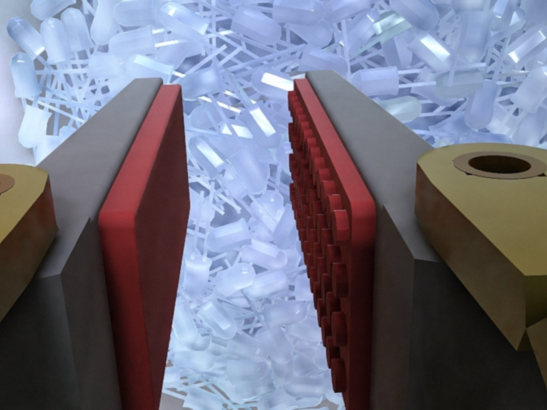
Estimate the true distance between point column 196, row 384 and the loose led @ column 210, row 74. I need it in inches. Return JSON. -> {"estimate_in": 2.8}
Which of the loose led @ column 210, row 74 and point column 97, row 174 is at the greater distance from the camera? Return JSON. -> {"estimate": "loose led @ column 210, row 74"}
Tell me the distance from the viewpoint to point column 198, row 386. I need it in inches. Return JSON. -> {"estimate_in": 6.0}
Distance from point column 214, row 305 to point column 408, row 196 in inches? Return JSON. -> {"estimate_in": 3.6}
